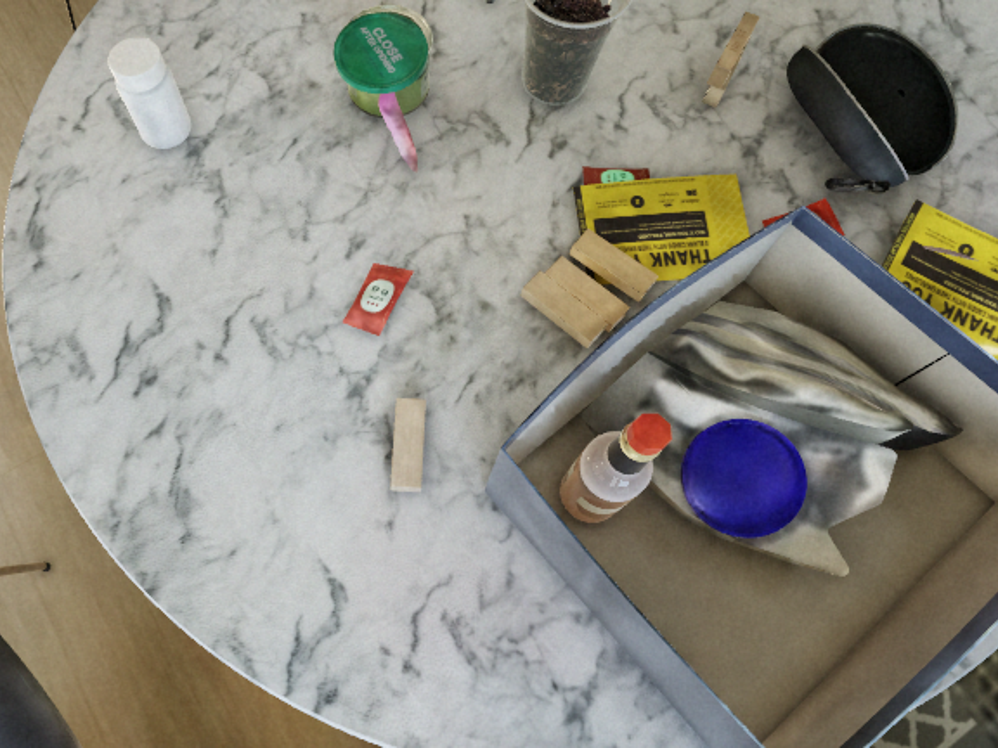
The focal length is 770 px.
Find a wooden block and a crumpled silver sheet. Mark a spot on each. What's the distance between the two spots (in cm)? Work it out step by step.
Wooden block: at (411, 482), depth ~ 61.6 cm
Crumpled silver sheet: at (723, 374), depth ~ 57.2 cm
Difference in the image plane ~ 24.5 cm
Depth difference = 61.6 - 57.2 = 4.4 cm
Straight-line distance = sqrt(difference in the image plane**2 + depth difference**2) = sqrt(24.5**2 + 4.4**2) = 24.9 cm
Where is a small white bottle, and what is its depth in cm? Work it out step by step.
Pixel: (155, 128)
Opposite edges: (132, 119), (181, 99)
Span in the image = sqrt((181 - 132)**2 + (119 - 99)**2) = 53 px
True span ~ 4.9 cm
Depth = focal length * true span / span in the image = 770 * 4.9 / 53 = 71.2 cm
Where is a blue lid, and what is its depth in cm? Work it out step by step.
Pixel: (742, 489)
Opposite edges: (681, 478), (806, 478)
Span in the image = 806 - 681 = 125 px
True span ~ 8.7 cm
Depth = focal length * true span / span in the image = 770 * 8.7 / 125 = 53.6 cm
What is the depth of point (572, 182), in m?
0.733
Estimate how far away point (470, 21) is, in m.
0.810
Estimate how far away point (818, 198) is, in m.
0.719
